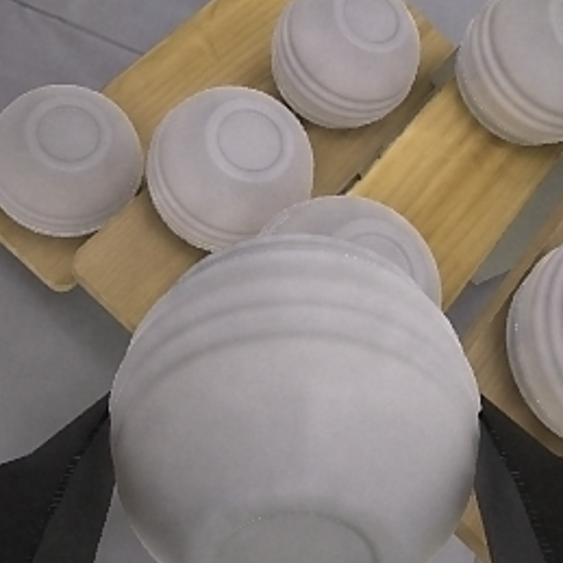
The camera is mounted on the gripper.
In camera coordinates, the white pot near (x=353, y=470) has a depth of 4.0 in.
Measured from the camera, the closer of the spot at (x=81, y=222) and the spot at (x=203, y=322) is the spot at (x=203, y=322).
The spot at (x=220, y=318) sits 4.3 in from the camera.
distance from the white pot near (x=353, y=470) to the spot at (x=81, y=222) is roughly 8.6 in
